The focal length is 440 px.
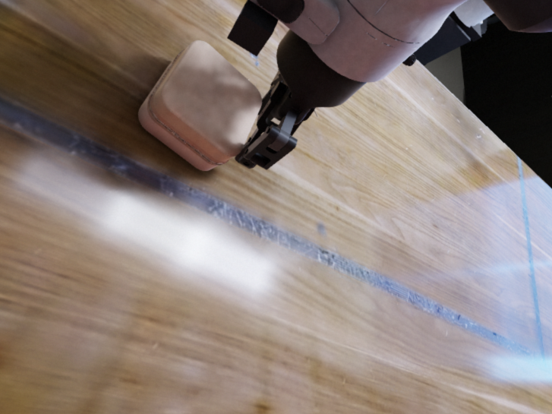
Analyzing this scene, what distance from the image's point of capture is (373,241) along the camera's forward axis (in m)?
0.619

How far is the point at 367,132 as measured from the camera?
674 mm

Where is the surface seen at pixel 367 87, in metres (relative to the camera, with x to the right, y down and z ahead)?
(0.148, -0.193, 0.707)

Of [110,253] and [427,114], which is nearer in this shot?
[110,253]

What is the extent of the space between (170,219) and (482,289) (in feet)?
1.991

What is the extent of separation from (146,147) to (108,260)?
0.113 meters

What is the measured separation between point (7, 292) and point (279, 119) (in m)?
0.255

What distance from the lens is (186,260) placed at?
41.8 centimetres

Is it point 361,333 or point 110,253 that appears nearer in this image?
point 110,253

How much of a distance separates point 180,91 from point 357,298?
33.9cm

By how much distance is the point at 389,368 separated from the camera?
0.577m

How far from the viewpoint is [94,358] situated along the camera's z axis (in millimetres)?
345

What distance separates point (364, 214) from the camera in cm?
62.0

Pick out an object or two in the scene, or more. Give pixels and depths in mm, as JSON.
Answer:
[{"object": "pink jewelry box", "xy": [194, 116], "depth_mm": 397}]

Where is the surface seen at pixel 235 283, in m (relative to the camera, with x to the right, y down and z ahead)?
(-0.041, 0.077, 0.449)

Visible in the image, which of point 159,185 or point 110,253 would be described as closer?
point 110,253

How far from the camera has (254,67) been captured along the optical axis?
0.542m

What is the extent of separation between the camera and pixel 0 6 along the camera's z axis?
0.352 metres
